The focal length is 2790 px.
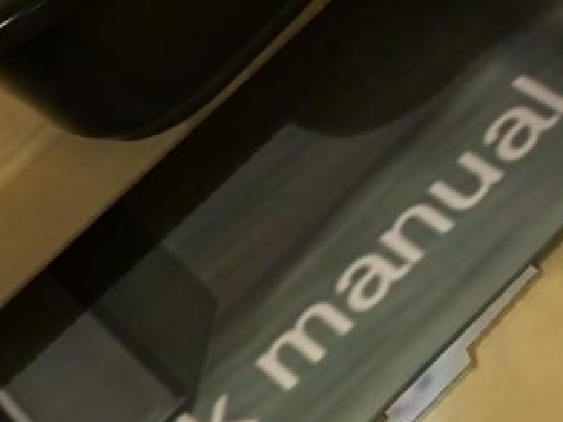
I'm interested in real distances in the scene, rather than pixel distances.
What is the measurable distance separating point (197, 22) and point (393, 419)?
0.214 feet

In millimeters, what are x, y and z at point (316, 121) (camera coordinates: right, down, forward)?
(6, -15, 471)

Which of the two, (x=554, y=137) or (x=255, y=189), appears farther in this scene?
(x=255, y=189)

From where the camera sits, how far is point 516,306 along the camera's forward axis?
0.412m

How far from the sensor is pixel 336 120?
467mm

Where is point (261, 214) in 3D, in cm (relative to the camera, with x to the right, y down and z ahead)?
(-0.3, 0.1, 46.2)

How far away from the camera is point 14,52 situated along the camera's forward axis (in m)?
0.404

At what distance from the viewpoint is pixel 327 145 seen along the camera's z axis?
464mm

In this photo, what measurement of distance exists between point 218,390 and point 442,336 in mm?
42

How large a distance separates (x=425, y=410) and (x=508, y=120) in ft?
0.181

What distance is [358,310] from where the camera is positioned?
0.429 meters

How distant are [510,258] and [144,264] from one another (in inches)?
3.18

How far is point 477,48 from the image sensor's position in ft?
1.499

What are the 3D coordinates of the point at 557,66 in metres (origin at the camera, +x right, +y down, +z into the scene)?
(0.044, -0.023, 0.441)

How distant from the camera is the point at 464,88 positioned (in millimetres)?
452

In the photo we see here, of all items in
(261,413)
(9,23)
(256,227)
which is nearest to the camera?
(9,23)

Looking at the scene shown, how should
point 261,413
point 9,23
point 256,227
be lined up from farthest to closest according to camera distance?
point 256,227 > point 261,413 > point 9,23

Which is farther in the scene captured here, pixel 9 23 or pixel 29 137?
pixel 29 137

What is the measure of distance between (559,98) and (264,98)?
68 millimetres

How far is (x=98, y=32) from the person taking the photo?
40.3 centimetres

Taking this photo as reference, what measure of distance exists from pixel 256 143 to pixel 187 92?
0.200ft

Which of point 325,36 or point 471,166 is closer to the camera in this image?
point 471,166

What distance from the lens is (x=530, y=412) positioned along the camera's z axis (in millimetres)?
395
